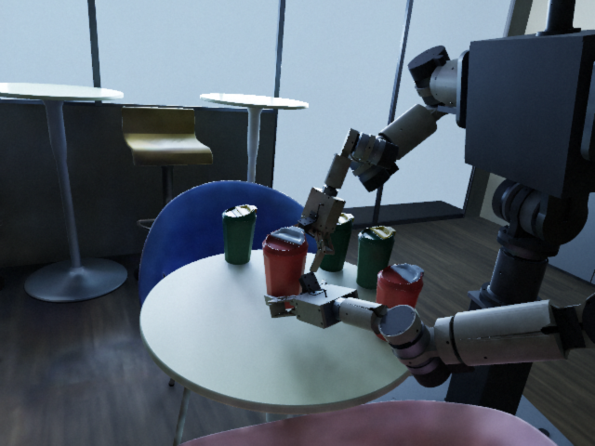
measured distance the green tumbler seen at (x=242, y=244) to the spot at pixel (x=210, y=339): 32.4 centimeters.
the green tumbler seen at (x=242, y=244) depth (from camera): 108.7 centimeters.
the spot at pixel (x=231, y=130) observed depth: 267.3 centimeters.
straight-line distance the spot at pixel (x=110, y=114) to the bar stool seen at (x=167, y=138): 34.7 centimeters.
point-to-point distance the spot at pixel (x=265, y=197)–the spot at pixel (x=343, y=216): 44.1 centimeters.
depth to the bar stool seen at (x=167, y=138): 232.2 centimeters.
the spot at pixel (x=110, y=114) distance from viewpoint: 233.7 centimeters.
